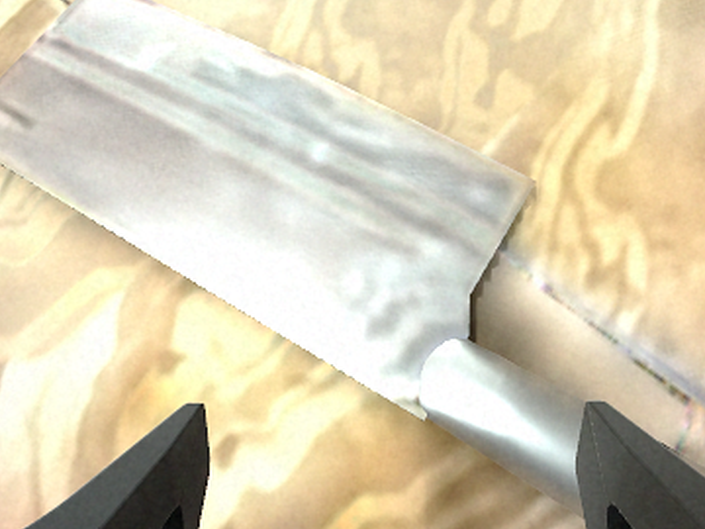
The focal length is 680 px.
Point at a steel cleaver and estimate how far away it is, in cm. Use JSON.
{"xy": [124, 75], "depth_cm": 27.3}
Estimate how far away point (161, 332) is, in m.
0.241
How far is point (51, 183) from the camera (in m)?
0.253
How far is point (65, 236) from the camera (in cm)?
25.4
